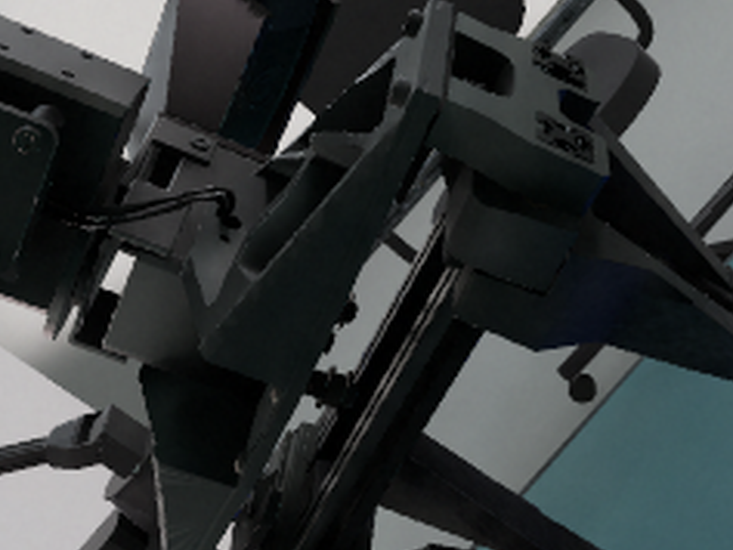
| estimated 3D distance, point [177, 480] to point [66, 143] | 68mm. |
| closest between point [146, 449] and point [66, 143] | Point [66, 143]. |
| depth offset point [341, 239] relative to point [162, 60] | -83mm. |
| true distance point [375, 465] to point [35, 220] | 86mm. |
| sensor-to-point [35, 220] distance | 225mm. |
